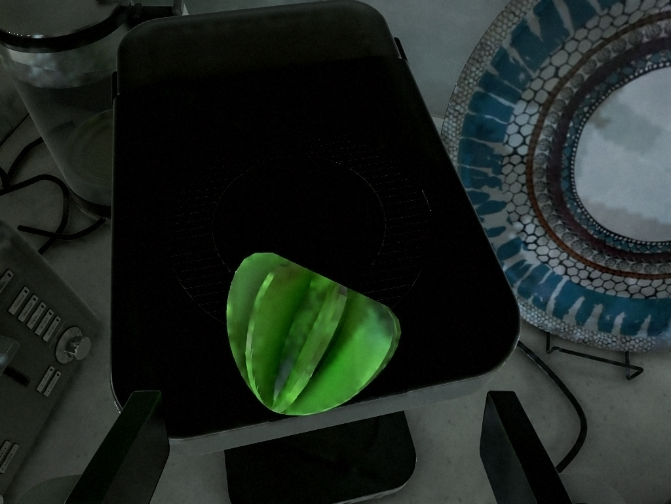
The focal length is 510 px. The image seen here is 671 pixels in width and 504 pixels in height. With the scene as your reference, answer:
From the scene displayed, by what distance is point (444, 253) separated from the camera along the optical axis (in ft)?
0.736

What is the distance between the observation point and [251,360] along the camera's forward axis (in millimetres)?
157

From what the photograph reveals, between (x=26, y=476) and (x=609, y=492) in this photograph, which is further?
(x=26, y=476)

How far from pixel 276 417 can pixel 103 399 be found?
1.351ft

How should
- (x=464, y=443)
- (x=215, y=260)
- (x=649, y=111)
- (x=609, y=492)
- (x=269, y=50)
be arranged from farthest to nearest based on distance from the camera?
1. (x=464, y=443)
2. (x=649, y=111)
3. (x=269, y=50)
4. (x=215, y=260)
5. (x=609, y=492)

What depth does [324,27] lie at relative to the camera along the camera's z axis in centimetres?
31.7

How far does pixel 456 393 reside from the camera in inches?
8.64

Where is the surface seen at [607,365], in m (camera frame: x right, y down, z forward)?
(0.299, 0.125, 0.558)

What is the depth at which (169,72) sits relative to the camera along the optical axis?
29.4 cm

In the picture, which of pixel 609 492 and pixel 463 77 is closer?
pixel 609 492

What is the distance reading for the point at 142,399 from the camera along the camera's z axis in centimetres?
12.7

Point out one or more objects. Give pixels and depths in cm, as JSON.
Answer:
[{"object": "toaster", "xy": [40, 367], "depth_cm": 47.7}, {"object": "plate stand", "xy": [635, 367], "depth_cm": 52.4}]

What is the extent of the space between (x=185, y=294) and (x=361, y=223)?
8.3 centimetres

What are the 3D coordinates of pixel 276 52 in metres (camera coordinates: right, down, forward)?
(-0.036, -0.120, 0.305)

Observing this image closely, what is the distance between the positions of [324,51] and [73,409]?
443mm

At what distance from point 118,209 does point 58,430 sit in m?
0.381

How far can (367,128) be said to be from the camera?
0.871 feet

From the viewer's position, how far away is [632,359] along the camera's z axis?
1.846 feet
